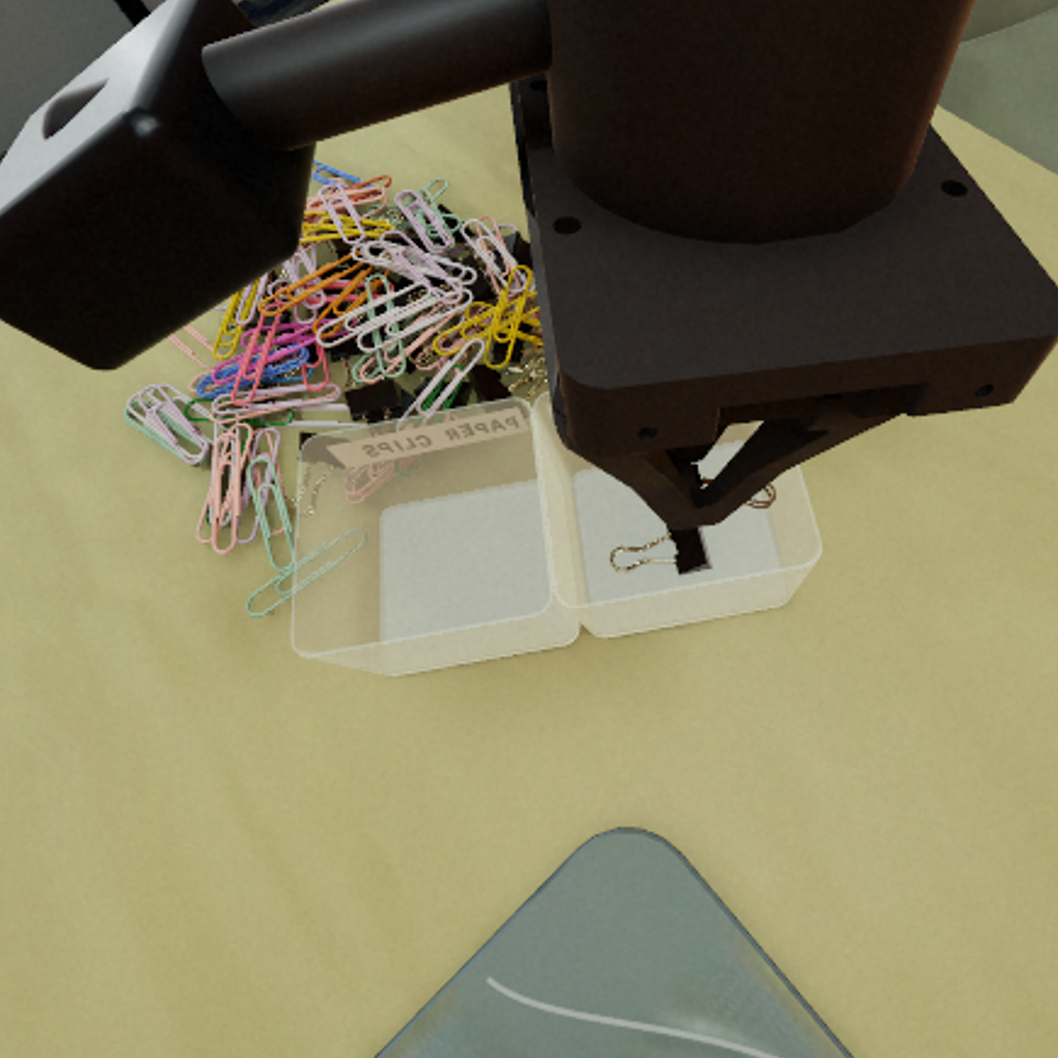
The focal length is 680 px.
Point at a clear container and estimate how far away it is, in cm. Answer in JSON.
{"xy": [524, 521], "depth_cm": 25.2}
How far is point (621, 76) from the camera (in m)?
0.080
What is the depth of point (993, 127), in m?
0.677
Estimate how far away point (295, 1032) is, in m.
0.197
